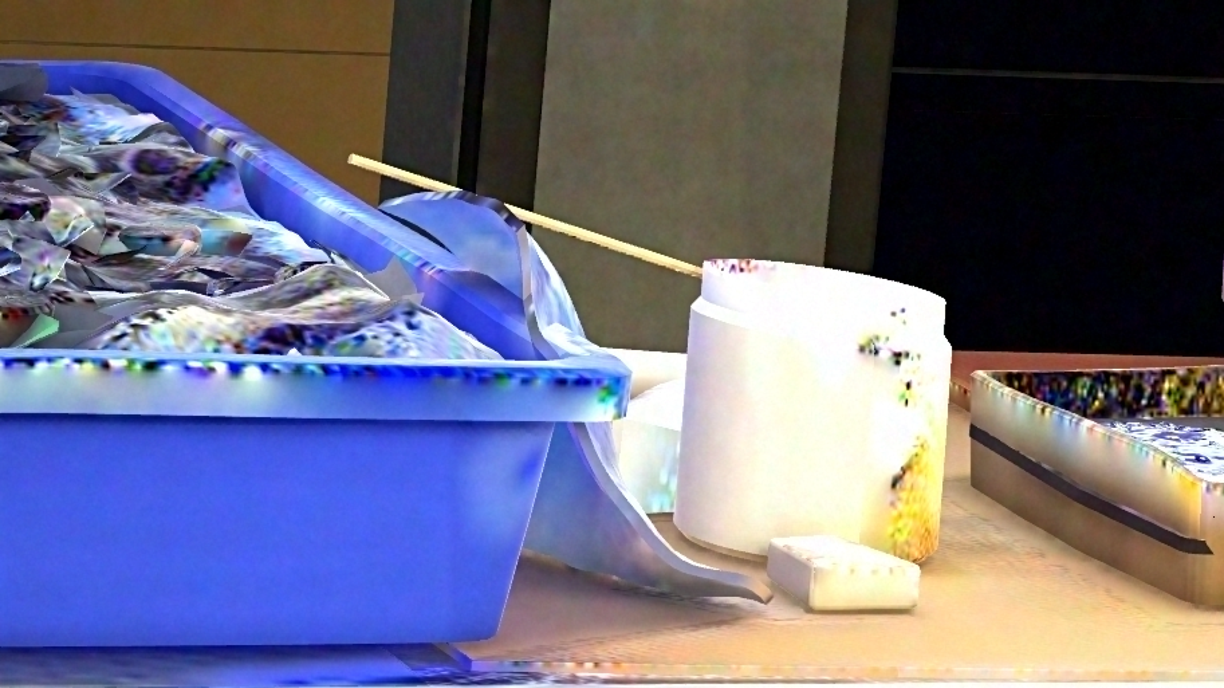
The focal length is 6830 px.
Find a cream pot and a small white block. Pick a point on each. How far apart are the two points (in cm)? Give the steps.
Cream pot: pixel (807, 370), depth ≈ 180.6 cm
Small white block: pixel (888, 577), depth ≈ 177.7 cm
Gap in the image plane ≈ 5.9 cm
Depth gap = 180.6 - 177.7 = 2.9 cm
Total distance = √(gap in the image plane² + depth gap²) = √(5.9² + 2.9²) = 6.6 cm
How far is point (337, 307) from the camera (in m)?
1.708
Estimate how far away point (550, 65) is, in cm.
219.5
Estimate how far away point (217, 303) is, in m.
1.700
